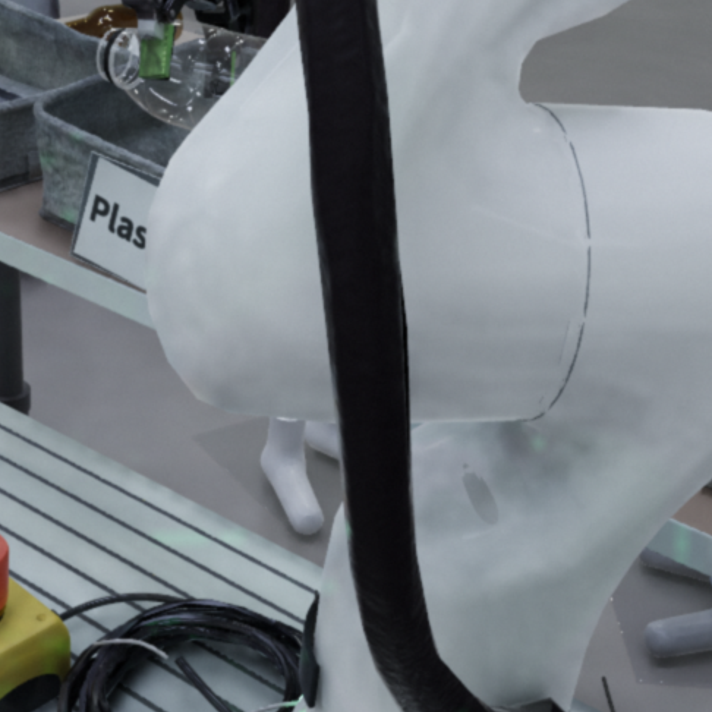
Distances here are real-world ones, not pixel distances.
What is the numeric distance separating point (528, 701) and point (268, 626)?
31.1cm

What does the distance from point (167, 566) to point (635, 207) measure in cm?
52.8

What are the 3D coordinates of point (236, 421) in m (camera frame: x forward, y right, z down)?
(2.392, -0.232, 0.127)

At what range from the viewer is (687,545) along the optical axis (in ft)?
2.264

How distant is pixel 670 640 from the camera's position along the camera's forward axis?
6.118ft

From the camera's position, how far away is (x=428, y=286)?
37.3 centimetres

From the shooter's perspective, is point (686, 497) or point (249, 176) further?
point (686, 497)

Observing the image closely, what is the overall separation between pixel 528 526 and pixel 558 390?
0.061 metres

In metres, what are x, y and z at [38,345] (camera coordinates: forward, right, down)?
(2.579, -0.667, -0.023)

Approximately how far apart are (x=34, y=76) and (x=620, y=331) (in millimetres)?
956

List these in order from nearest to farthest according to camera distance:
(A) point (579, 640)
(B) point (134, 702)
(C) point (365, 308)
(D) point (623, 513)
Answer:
(C) point (365, 308) → (D) point (623, 513) → (A) point (579, 640) → (B) point (134, 702)

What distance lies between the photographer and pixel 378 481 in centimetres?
30.0

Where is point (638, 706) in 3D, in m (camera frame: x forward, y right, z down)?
(1.806, 0.410, 0.510)

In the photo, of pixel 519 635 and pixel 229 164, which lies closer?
pixel 229 164

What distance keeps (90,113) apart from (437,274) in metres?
0.690

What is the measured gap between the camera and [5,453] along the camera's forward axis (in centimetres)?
93.4

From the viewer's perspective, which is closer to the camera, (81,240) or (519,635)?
(519,635)

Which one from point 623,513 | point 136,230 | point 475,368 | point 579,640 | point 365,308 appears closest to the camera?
point 365,308

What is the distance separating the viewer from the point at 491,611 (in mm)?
441

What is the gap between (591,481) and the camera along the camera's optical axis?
17.14 inches

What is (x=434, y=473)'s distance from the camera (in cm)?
46.5

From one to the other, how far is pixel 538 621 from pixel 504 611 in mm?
15

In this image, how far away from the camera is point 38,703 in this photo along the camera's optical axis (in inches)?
27.58
